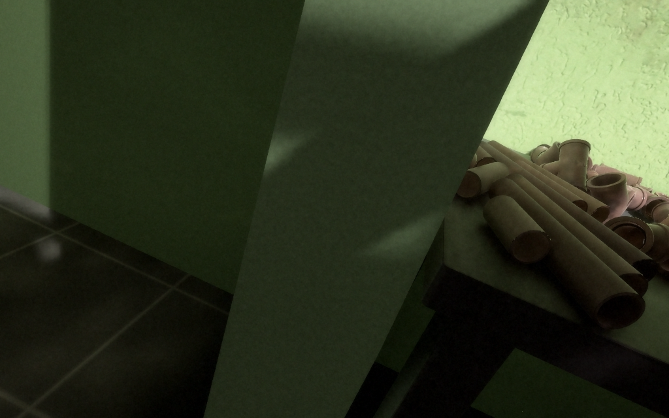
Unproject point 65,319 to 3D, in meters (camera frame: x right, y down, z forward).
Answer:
(-0.673, 0.277, 0.892)

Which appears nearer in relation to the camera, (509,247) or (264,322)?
(509,247)

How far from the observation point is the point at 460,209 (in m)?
0.297

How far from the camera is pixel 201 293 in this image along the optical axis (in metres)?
1.106

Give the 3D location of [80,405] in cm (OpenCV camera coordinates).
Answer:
(-52.7, 40.8, 73.9)

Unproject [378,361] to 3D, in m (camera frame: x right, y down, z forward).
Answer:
(0.134, 0.465, 1.084)

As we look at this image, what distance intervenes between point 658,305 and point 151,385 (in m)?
0.926

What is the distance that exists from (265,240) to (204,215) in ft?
2.848

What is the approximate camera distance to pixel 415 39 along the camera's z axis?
191 millimetres

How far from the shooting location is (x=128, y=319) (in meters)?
0.949

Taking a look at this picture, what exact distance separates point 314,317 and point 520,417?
1.064 metres

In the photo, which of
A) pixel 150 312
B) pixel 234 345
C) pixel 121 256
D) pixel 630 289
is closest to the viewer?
pixel 630 289

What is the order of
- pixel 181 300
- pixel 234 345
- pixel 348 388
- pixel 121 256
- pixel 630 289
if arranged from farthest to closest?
pixel 121 256 > pixel 181 300 > pixel 234 345 > pixel 348 388 > pixel 630 289

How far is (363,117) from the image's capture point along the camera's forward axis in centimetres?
21.1

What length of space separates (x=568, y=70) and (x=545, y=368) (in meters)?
0.739

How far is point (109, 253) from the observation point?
3.707 ft

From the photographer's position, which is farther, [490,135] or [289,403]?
[490,135]

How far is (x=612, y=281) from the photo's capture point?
0.195 metres

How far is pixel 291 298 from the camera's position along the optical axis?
0.879ft

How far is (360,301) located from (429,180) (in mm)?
99

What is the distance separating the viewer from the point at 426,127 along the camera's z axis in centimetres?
20.3

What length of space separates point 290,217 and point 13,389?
867 mm

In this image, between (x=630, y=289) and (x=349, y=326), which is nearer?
(x=630, y=289)
